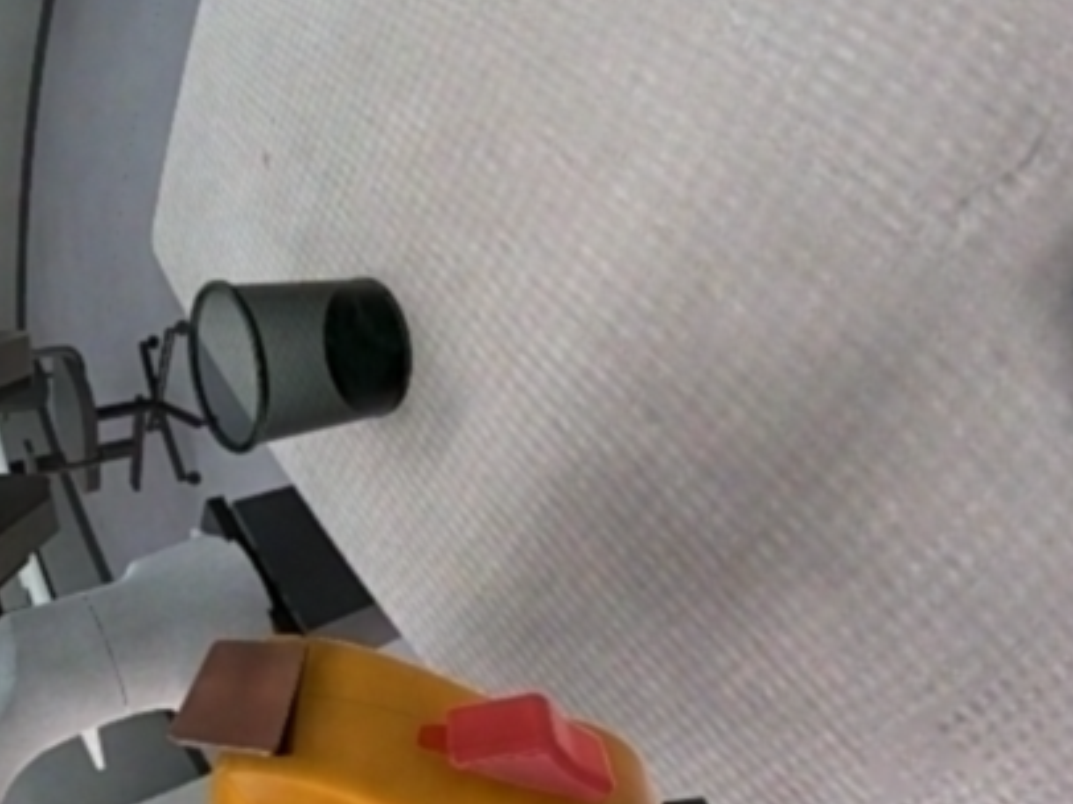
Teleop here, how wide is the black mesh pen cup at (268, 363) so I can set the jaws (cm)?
7.7 cm.
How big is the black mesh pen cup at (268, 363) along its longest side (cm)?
12.3 cm.
